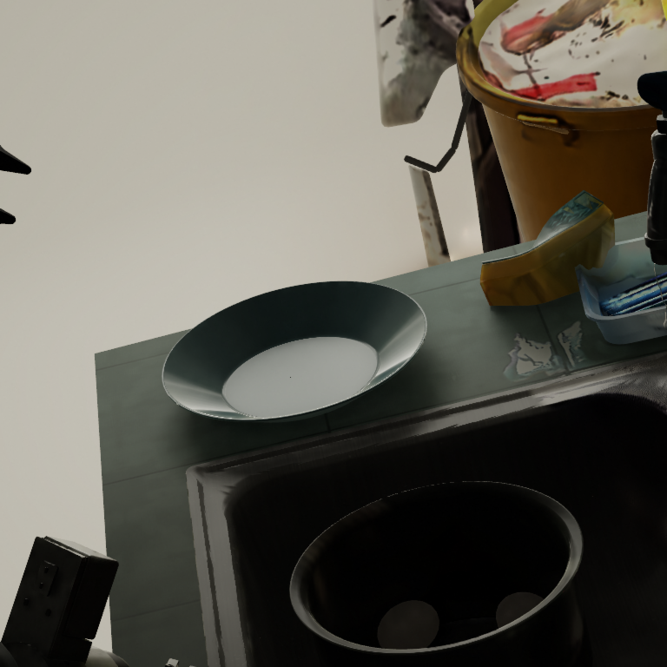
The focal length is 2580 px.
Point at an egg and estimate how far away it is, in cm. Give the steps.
Pixel: (412, 614)
Edges: (379, 624), (439, 624)
Span in the image = 439 − 379 = 60 px
Real span ≈ 4.8 cm
Depth = focal length × real span ÷ span in the image = 2580 × 4.8 ÷ 60 = 206.4 cm
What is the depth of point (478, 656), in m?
1.889
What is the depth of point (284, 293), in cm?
231.6
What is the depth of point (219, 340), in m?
2.285
